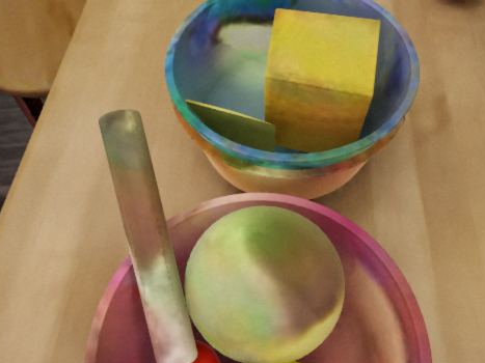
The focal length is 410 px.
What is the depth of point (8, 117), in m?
1.54
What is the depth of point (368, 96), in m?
0.18
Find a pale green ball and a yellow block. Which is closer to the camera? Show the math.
Pale green ball: at (274, 253), depth ≈ 14.3 cm
Yellow block: at (314, 117), depth ≈ 20.1 cm
Comparison: 14.3 < 20.1
Closer to the camera: pale green ball
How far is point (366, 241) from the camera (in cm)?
16.5
